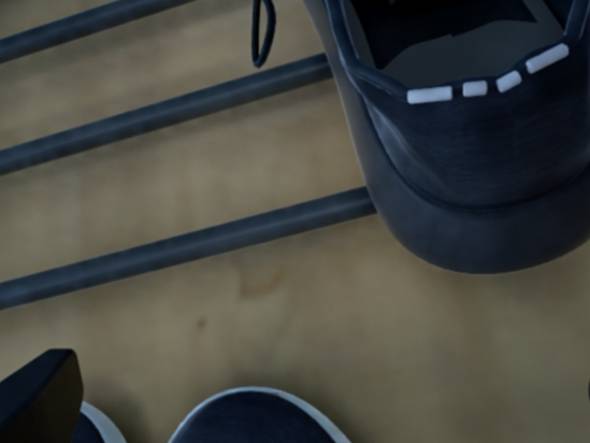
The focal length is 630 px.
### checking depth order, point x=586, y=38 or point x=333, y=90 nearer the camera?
point x=586, y=38

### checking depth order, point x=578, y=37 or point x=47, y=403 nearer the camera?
point x=47, y=403

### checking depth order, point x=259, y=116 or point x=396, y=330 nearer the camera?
point x=396, y=330

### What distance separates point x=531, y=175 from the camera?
approximately 18.6 cm

